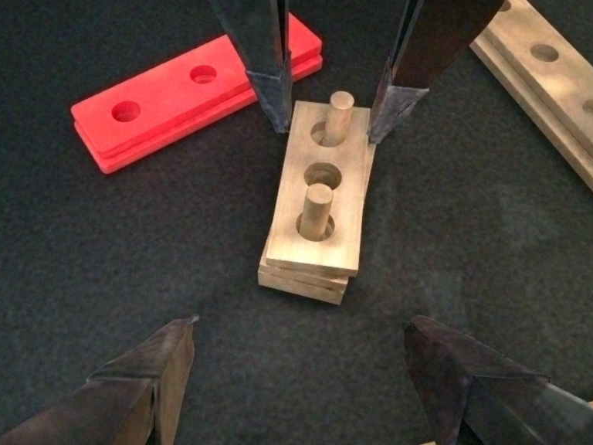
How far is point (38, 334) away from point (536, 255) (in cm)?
17.5

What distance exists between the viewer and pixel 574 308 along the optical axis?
17.2 cm

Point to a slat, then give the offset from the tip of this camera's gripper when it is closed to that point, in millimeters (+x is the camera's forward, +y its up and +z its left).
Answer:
[348,212], offset (48, 27, -16)

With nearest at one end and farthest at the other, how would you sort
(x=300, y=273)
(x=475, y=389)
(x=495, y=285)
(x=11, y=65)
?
1. (x=475, y=389)
2. (x=300, y=273)
3. (x=495, y=285)
4. (x=11, y=65)

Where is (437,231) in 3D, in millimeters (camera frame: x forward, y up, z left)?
(185, -3, -52)

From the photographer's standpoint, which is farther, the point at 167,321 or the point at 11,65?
the point at 11,65

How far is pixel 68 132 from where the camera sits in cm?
19.9

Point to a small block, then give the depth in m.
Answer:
(313, 212), 0.144 m

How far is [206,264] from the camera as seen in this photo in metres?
0.172

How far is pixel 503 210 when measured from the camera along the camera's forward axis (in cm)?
19.1

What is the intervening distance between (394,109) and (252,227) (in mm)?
65

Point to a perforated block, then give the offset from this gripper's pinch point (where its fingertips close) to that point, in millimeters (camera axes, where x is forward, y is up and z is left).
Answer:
(159, 95), offset (84, 76, 57)

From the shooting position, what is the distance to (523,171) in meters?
0.202

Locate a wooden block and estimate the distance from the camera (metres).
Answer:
(560, 79), 0.214 metres

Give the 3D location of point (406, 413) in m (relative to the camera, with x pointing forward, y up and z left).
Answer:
(0.151, -0.058, -0.033)

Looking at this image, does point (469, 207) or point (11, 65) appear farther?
point (11, 65)

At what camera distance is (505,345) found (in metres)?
0.164

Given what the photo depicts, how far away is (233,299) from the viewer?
0.166 m

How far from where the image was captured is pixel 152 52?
22.6 centimetres

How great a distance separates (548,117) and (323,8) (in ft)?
0.390
